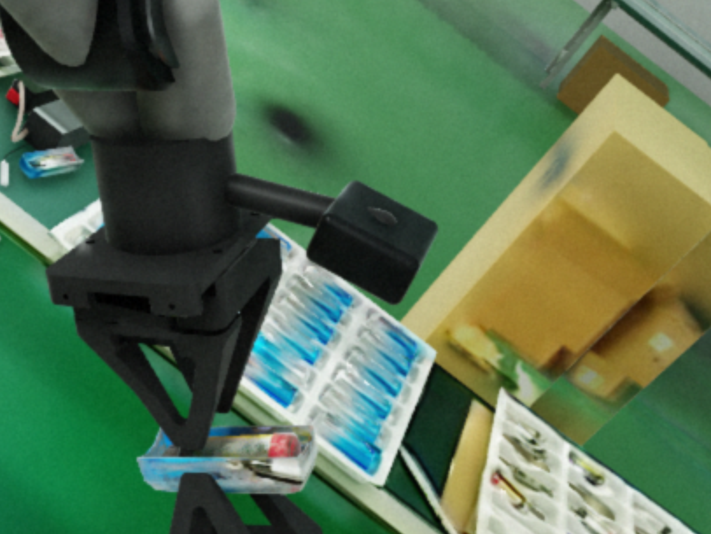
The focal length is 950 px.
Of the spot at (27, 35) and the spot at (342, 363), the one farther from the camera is the spot at (342, 363).
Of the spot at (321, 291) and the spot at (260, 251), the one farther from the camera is the spot at (321, 291).
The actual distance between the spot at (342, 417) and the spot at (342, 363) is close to 8.4 cm.
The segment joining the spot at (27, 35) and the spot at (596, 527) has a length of 109.5 cm.
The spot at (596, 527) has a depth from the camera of 123.6 cm.
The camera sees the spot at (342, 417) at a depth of 111.9 cm.
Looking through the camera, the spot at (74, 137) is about 117.7 cm away.
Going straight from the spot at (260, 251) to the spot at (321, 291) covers 87.5 cm.
